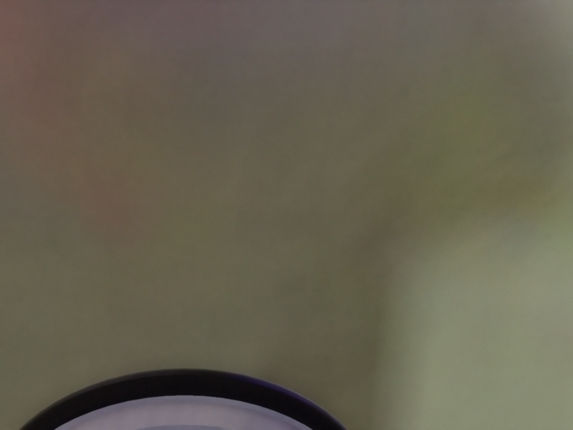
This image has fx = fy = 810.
The estimated depth of pixel (120, 269) from the camera is twelve centimetres.
Pixel (92, 397) has a depth from the camera of eight centimetres.
The scene depth at pixel (544, 287) is thirteen centimetres.
In this image, the depth of pixel (133, 116) is roughly twelve centimetres.
The photo places pixel (306, 276) at a depth of thirteen centimetres.
